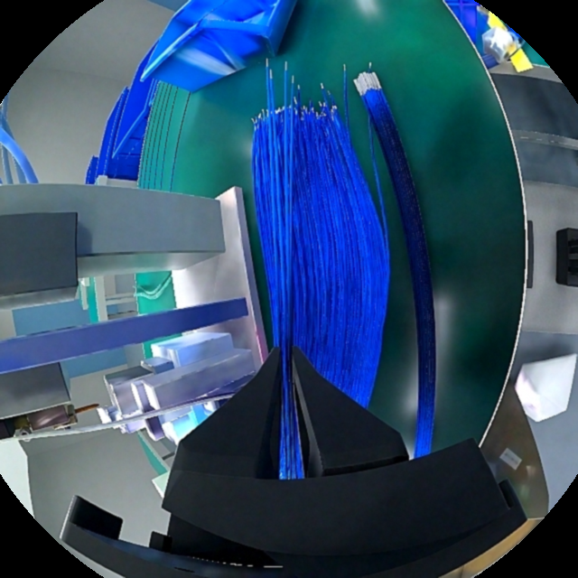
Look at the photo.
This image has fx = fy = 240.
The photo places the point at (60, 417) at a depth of 0.08 m.
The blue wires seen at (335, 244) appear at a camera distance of 0.12 m.
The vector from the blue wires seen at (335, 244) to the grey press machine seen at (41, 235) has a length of 0.16 m.
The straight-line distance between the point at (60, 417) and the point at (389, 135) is 0.26 m.
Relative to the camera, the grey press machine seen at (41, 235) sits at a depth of 0.07 m.
